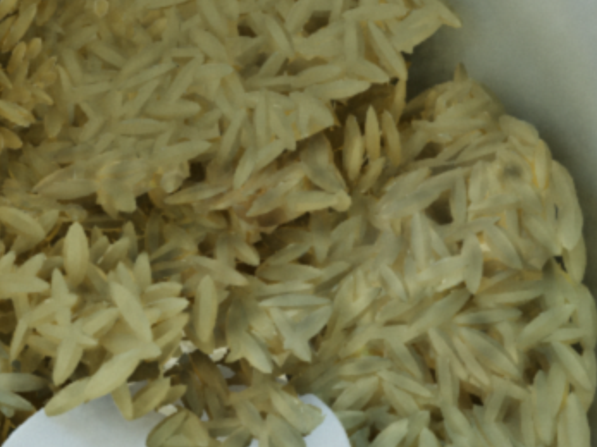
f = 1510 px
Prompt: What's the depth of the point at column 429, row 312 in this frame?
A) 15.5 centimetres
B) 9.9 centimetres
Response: A) 15.5 centimetres

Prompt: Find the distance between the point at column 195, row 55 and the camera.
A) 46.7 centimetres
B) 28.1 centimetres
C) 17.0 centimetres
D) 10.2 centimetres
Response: C) 17.0 centimetres

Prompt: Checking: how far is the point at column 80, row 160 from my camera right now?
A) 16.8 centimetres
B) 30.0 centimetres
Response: A) 16.8 centimetres

